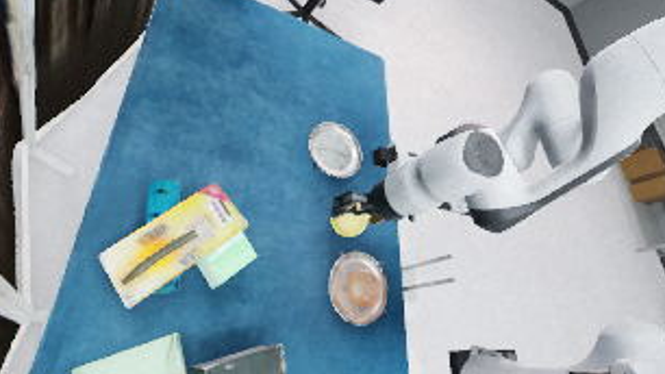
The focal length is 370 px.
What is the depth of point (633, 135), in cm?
47.7
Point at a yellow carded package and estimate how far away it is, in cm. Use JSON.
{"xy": [142, 272], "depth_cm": 51.0}
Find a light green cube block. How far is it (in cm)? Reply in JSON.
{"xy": [211, 266], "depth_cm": 54.6}
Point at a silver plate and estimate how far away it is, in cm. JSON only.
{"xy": [329, 138], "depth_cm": 85.8}
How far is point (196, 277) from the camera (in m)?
0.590
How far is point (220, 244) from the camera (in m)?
0.553
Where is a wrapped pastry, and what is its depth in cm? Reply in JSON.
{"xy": [361, 285], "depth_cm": 70.5}
